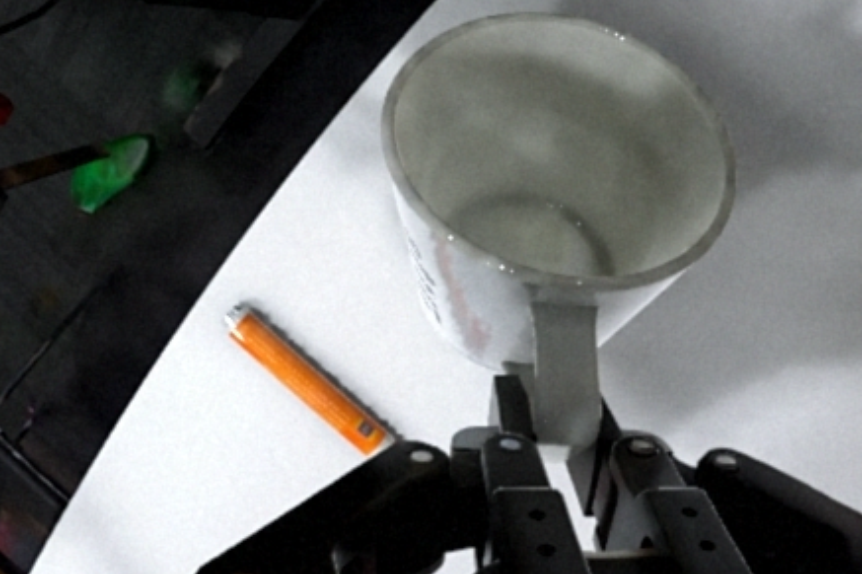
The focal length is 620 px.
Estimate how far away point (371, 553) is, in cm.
10.6
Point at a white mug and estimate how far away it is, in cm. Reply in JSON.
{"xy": [567, 225], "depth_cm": 23.4}
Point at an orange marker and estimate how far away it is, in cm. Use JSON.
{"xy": [328, 393], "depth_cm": 30.1}
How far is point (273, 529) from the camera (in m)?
0.096
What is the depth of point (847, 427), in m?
0.272
